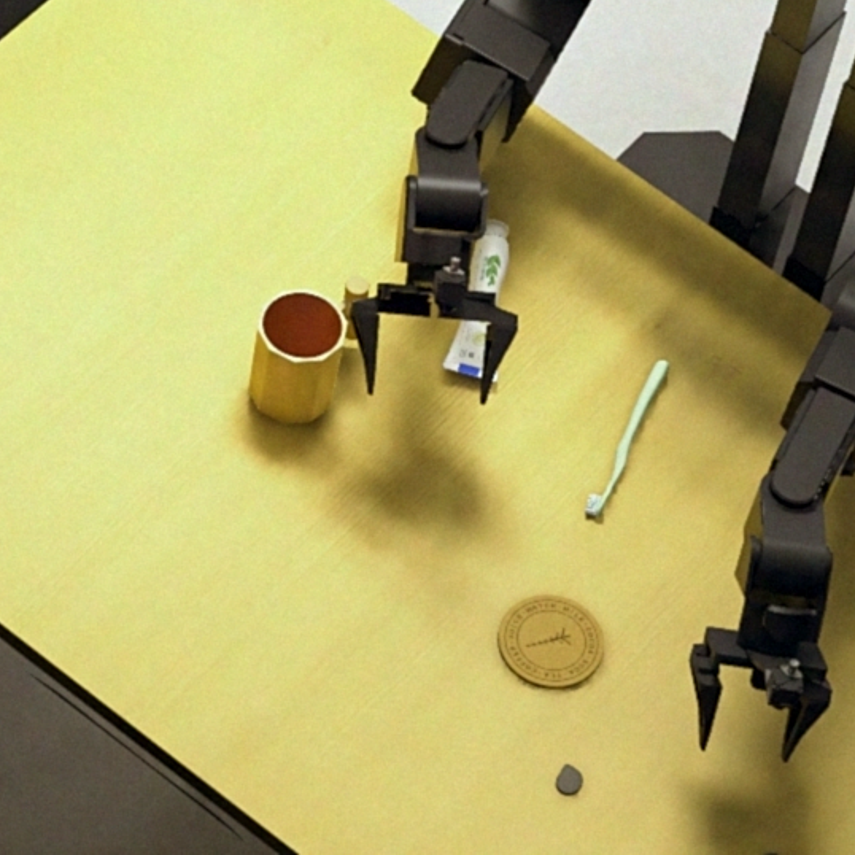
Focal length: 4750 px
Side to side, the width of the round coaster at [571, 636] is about 0.10 metres.
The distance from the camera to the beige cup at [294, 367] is 4.34 metres.
